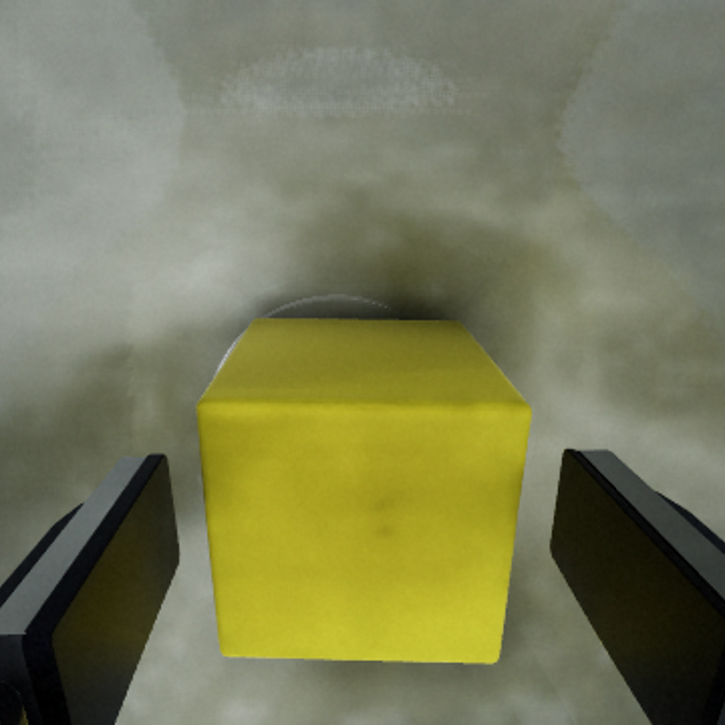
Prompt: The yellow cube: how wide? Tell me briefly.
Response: 4.8 centimetres

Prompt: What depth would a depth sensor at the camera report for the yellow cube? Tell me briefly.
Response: 7.9 centimetres or so.

